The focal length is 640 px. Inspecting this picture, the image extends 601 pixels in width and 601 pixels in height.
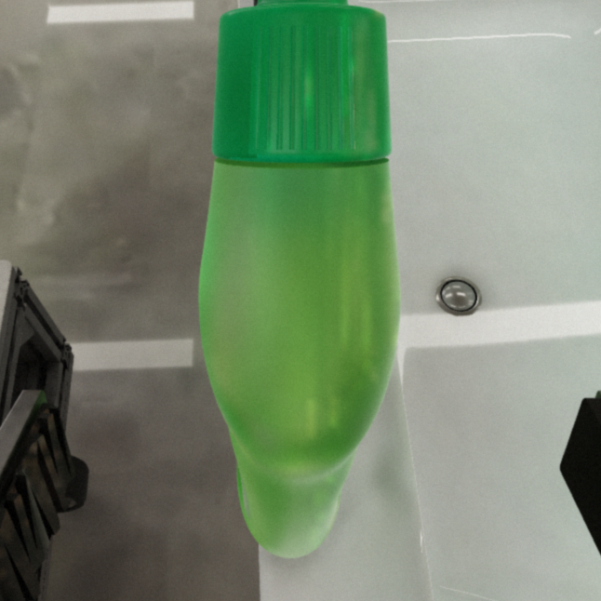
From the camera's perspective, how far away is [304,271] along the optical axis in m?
0.10

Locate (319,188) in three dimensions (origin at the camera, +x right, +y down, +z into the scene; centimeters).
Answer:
(0.3, -1.7, 9.8)

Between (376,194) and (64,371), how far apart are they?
58.2cm

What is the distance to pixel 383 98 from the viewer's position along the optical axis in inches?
4.11

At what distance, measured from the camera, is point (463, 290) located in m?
0.86

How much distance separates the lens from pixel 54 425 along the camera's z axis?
0.366ft

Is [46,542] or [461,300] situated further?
[461,300]

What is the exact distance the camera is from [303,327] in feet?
0.34

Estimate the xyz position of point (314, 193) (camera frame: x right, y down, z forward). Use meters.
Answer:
(0.002, -0.016, 0.098)

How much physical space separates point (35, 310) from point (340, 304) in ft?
1.68

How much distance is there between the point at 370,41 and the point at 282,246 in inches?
1.34

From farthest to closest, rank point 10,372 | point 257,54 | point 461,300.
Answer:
1. point 461,300
2. point 10,372
3. point 257,54

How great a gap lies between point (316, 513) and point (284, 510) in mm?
11

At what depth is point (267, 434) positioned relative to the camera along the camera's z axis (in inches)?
4.61

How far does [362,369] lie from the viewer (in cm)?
11.2

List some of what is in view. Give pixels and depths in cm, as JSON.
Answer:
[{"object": "green bottle", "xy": [310, 343], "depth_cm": 10.6}]

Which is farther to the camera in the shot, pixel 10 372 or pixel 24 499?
pixel 10 372

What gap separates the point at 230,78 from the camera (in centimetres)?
10.1
